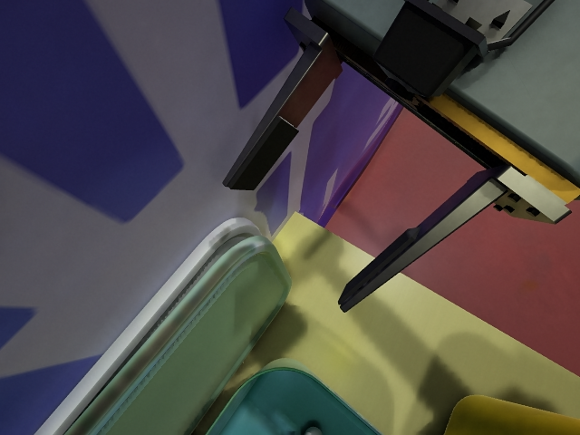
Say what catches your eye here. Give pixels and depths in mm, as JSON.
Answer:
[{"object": "green lid", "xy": [163, 387], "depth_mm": 211}]

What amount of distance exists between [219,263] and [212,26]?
0.496 feet

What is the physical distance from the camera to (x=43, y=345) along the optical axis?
0.383 ft

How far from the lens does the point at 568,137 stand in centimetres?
8.3

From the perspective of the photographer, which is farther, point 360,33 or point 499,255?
point 499,255

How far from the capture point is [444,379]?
1.168 ft

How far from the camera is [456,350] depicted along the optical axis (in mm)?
371

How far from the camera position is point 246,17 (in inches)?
4.39

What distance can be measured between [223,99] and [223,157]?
0.039 m

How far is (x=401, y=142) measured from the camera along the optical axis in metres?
1.449

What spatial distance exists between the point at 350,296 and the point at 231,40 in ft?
0.447

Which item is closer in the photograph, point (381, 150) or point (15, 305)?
point (15, 305)

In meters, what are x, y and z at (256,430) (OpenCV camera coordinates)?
(-0.045, 0.291, 0.332)

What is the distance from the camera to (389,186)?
1.329 metres

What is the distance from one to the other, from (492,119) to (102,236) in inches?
6.66

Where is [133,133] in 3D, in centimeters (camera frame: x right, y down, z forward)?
(-6.1, -3.3, 9.5)

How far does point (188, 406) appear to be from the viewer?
11.17 inches

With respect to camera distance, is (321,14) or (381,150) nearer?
(321,14)
